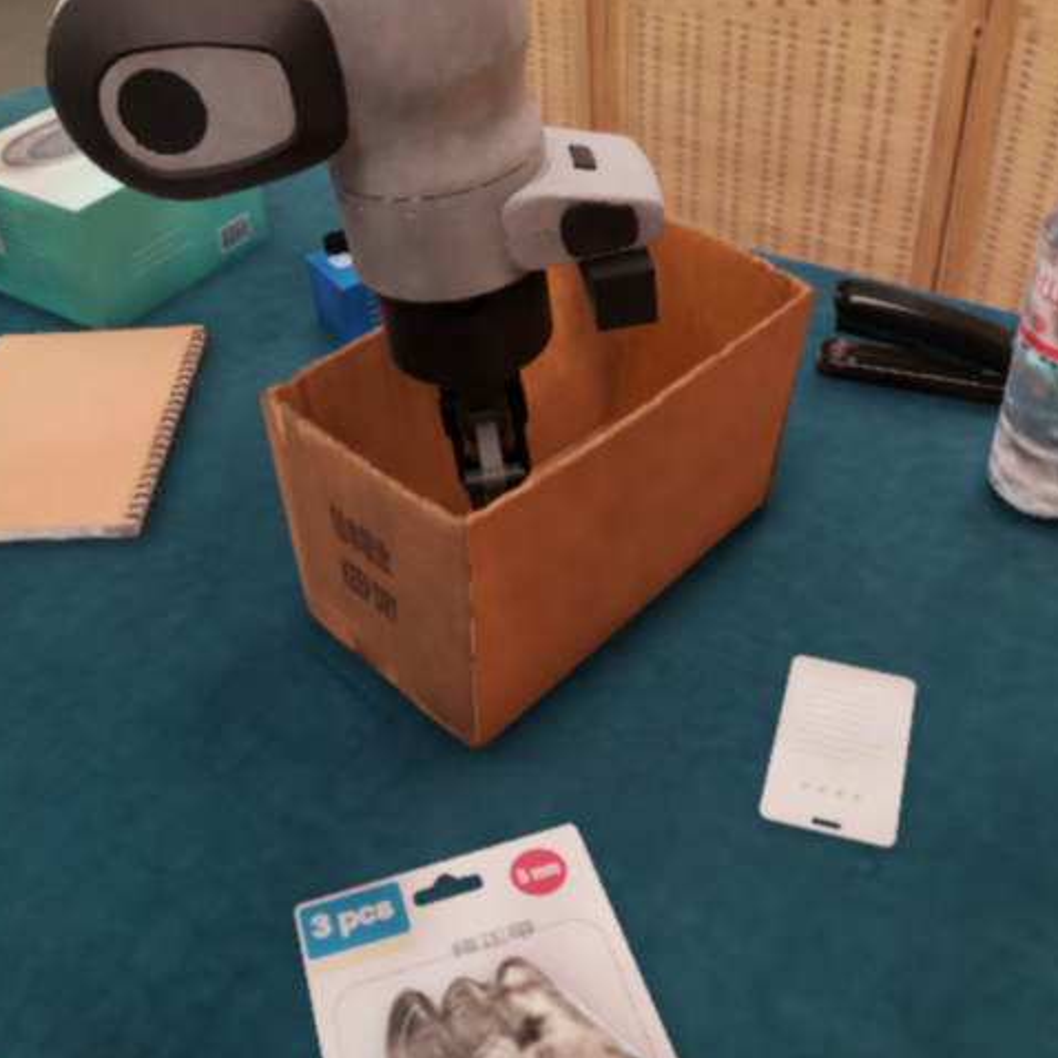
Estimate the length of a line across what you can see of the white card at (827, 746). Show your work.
Physical size ≈ 5.6 cm
Edge pixels: (777, 736), (905, 764)
Size in the image = √((905 − 777)² + (764 − 736)²) = 131 px
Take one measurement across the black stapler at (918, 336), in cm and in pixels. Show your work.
Physical size ≈ 5.7 cm
Edge pixels: (906, 391), (928, 299)
Size in the image = √((928 − 906)² + (391 − 299)²) = 95 px
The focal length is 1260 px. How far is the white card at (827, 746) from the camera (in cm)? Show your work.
Depth = focal length × physical size ÷ size in the image = 1260 × 5.6 ÷ 131 = 53.9 cm
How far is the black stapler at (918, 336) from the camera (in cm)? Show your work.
Depth = focal length × physical size ÷ size in the image = 1260 × 5.7 ÷ 95 = 75.6 cm
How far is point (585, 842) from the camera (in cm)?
54.5
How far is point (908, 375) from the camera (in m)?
0.770
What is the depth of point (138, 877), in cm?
54.9
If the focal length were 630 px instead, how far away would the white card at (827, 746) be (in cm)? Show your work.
Depth = focal length × physical size ÷ size in the image = 630 × 5.6 ÷ 131 = 26.9 cm
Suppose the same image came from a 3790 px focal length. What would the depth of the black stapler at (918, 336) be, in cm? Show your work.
Depth = focal length × physical size ÷ size in the image = 3790 × 5.7 ÷ 95 = 227.4 cm
